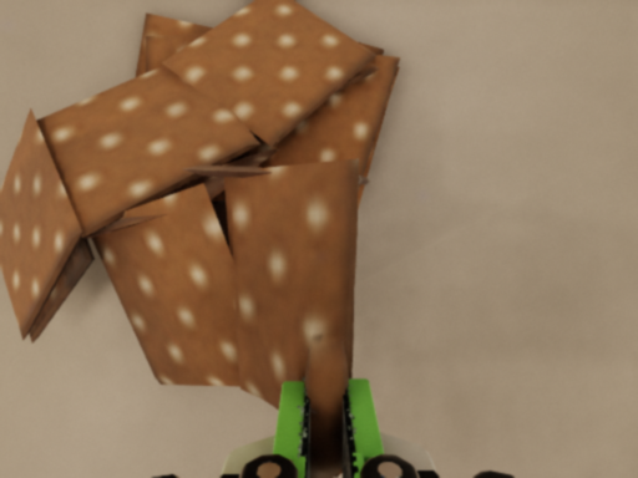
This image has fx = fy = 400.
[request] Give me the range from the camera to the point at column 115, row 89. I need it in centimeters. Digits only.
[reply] 22
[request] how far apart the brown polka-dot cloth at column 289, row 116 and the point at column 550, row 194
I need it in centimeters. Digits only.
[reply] 18
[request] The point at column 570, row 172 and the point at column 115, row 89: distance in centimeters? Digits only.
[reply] 28
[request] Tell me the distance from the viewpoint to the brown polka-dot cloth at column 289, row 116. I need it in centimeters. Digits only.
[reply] 21
